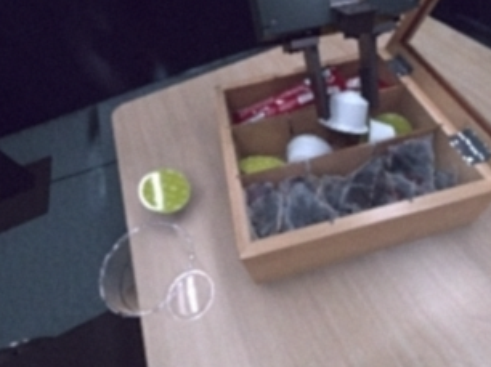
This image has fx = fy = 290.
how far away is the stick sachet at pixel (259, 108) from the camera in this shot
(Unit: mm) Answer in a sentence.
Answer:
The stick sachet at pixel (259, 108) has a depth from the camera of 371 millimeters.
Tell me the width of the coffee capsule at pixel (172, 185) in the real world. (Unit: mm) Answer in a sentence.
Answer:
The real-world width of the coffee capsule at pixel (172, 185) is close to 53 millimeters.
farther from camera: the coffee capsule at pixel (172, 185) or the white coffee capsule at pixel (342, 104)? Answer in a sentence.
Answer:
Between the coffee capsule at pixel (172, 185) and the white coffee capsule at pixel (342, 104), the object deeper in the scene is the coffee capsule.
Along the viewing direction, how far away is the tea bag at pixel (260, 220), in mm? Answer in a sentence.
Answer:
Seen from the camera, the tea bag at pixel (260, 220) lies at a depth of 259 millimeters.
